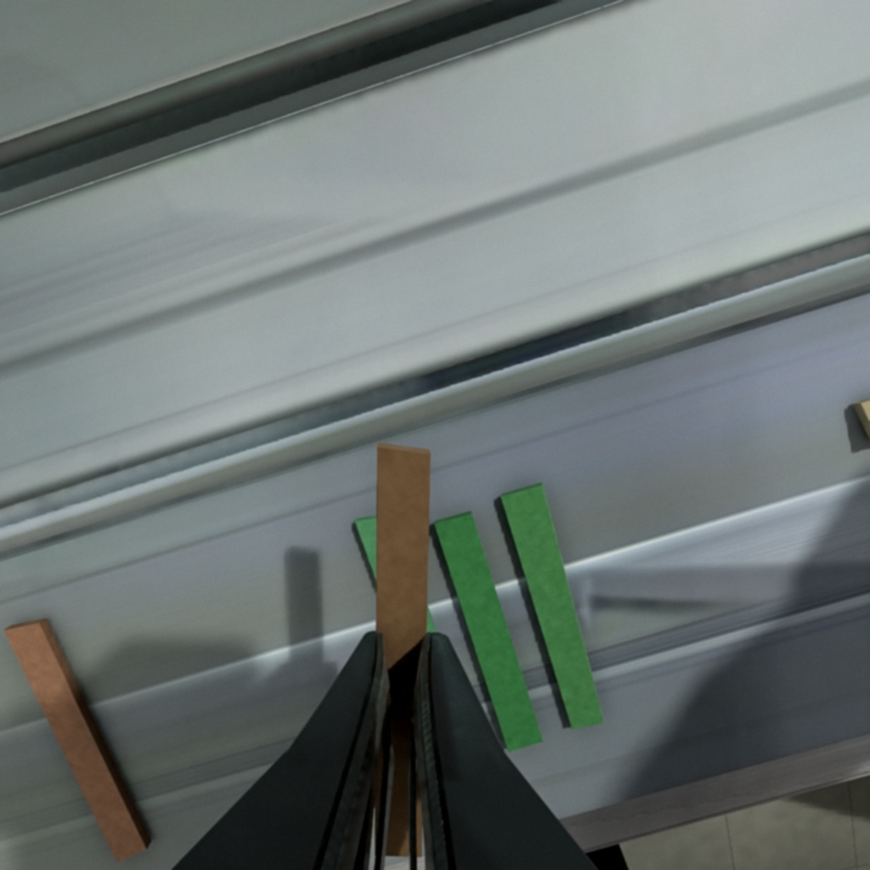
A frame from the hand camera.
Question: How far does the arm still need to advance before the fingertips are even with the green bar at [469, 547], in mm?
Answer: 49 millimeters

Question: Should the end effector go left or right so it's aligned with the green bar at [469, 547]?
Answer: right

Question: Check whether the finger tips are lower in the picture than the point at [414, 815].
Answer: no

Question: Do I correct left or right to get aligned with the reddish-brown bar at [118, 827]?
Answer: left

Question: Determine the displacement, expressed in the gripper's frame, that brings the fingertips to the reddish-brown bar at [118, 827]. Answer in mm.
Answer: 92 millimeters to the left, 99 millimeters down, 32 millimeters forward

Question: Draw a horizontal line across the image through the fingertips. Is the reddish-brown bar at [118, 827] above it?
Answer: no

